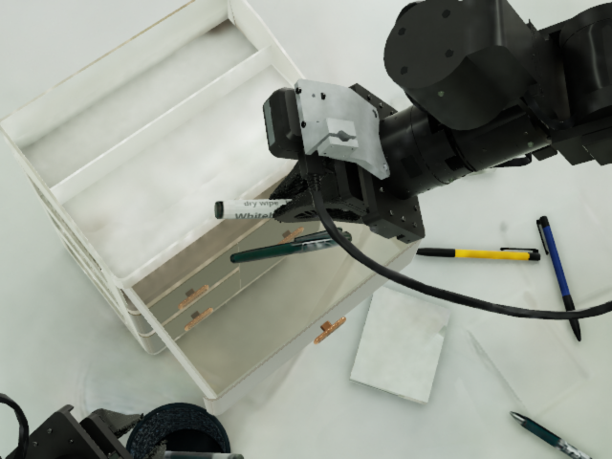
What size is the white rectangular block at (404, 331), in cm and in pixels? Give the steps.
True span ≈ 10.1 cm
Edge pixels: (387, 392), (414, 297)
Apparent span = √((414 - 387)² + (392 - 297)²) = 99 px
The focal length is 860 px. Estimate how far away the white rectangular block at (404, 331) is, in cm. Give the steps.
Distance = focal length · true span / apparent span = 860 · 10.1 / 99 = 87.7 cm
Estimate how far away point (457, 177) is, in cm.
56.6
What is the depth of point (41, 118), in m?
0.682
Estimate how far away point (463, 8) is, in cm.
47.3
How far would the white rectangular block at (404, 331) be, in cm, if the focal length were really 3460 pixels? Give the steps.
Distance = focal length · true span / apparent span = 3460 · 10.1 / 99 = 353.0 cm
